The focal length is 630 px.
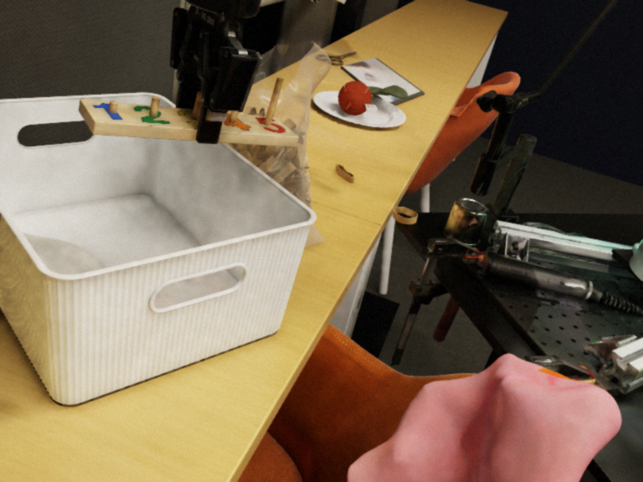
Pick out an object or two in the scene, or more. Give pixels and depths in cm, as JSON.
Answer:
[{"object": "metal cup", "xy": [472, 215], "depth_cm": 100.9}, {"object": "brown ring", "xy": [397, 218], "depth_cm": 105.9}, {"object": "wooden number peg board", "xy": [114, 112], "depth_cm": 57.8}]

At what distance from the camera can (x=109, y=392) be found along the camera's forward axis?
0.613 m

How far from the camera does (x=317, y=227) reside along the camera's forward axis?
991mm

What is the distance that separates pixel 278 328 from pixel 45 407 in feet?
0.870

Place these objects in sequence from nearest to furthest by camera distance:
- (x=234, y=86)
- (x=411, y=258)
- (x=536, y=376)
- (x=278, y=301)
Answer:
(x=536, y=376), (x=234, y=86), (x=278, y=301), (x=411, y=258)

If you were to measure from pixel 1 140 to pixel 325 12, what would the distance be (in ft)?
5.073

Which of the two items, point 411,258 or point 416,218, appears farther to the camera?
point 411,258

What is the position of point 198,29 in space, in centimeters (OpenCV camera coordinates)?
(-11.6, -19.8, 58.7)

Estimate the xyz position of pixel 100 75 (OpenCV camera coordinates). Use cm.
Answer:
(-36.4, -27.3, 103.7)

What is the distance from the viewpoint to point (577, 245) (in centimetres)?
100.3

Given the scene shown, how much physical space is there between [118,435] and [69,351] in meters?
0.093

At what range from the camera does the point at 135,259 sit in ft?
2.652

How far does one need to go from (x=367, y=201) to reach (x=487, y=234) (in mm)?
217

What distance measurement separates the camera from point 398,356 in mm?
1047

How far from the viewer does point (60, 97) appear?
31.93 inches

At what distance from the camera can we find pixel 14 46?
33.26 inches

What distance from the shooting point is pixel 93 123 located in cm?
55.2

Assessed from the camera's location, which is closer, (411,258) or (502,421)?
(502,421)
